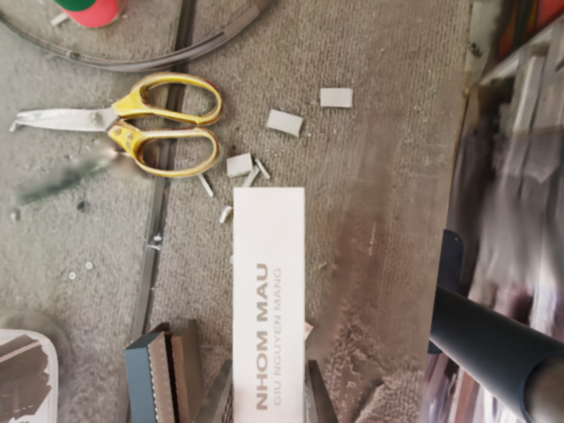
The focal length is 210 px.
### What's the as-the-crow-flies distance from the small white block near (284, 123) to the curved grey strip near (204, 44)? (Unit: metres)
0.101 m

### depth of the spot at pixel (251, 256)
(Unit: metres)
0.096 m

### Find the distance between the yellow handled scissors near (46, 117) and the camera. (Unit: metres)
0.196 m

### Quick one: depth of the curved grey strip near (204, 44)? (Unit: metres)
0.188 m

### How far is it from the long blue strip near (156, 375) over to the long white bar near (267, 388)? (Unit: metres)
0.105 m

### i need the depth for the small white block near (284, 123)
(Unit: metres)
0.190 m

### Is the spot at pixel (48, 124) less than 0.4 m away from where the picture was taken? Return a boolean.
True

